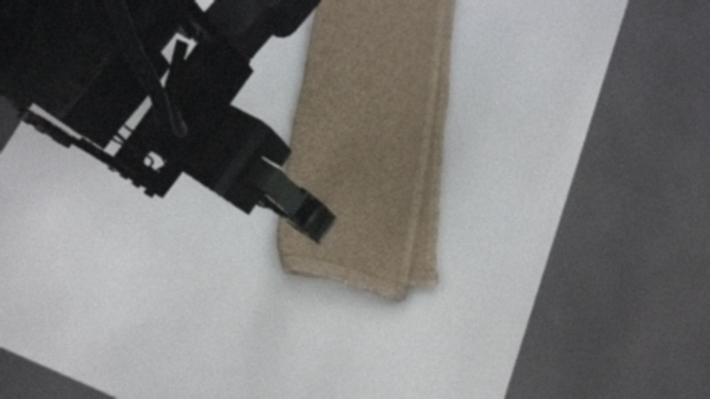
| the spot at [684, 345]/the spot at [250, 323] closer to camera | the spot at [250, 323] |
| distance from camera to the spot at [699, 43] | 65 inches |
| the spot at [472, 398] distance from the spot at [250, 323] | 10 inches |
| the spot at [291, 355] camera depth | 21 inches |
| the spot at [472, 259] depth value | 23 inches |
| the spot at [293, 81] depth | 24 inches |
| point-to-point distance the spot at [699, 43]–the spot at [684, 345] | 37 inches |
